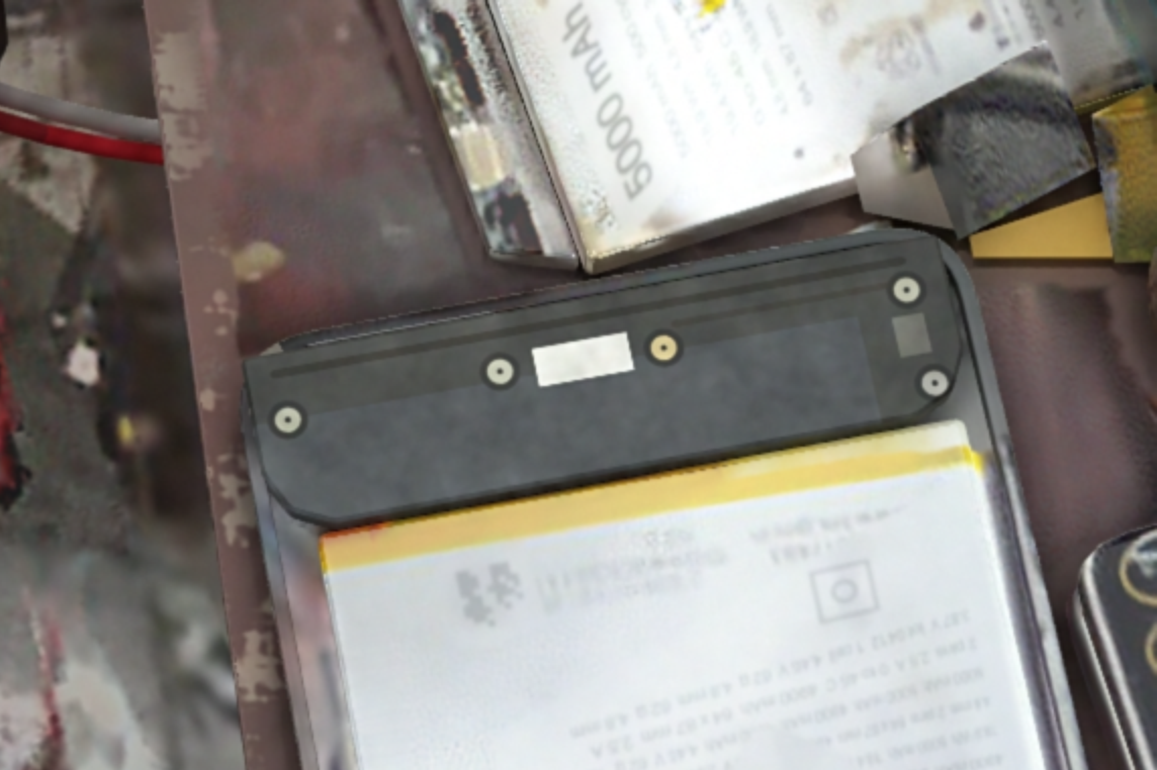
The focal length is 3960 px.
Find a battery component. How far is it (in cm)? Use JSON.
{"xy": [1030, 148], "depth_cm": 39.1}
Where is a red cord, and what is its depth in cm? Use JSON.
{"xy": [17, 124], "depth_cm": 60.8}
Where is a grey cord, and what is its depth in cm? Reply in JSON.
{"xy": [146, 128], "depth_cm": 62.4}
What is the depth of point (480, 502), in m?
0.381
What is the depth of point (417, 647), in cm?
37.6
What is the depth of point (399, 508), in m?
0.379
